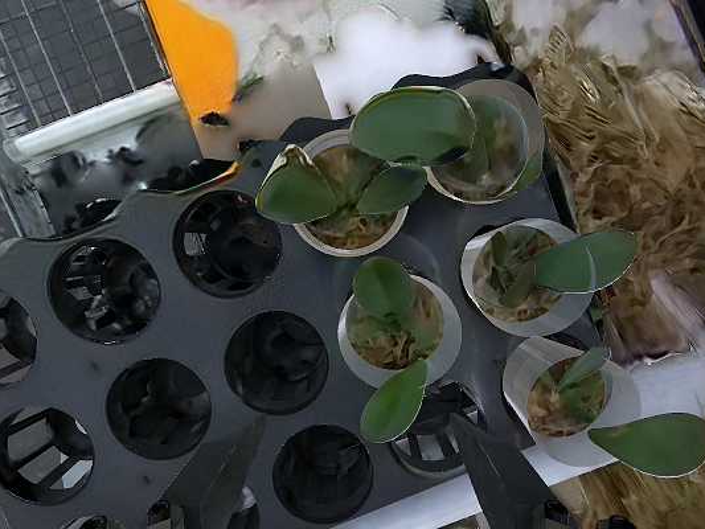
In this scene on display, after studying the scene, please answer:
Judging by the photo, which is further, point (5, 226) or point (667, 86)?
point (5, 226)

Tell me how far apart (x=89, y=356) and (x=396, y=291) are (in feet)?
0.714

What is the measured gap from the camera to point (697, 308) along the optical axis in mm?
281

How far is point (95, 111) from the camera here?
0.293m

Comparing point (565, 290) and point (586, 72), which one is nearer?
point (565, 290)

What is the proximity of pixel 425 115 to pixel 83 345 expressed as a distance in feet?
0.899

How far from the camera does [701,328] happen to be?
10.60 inches

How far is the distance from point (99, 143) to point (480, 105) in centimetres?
33.7

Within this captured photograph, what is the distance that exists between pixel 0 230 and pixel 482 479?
4.306 feet

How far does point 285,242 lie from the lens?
22.5 cm

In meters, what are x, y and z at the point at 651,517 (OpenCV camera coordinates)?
(0.228, 0.193, 0.241)

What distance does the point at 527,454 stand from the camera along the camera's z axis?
0.836 ft

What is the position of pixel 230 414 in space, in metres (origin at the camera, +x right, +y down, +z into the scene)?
(-0.087, 0.107, 0.233)

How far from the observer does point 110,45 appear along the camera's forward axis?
864mm

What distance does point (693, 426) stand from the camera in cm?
20.0

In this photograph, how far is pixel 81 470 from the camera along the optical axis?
0.695m

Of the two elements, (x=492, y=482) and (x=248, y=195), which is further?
(x=248, y=195)
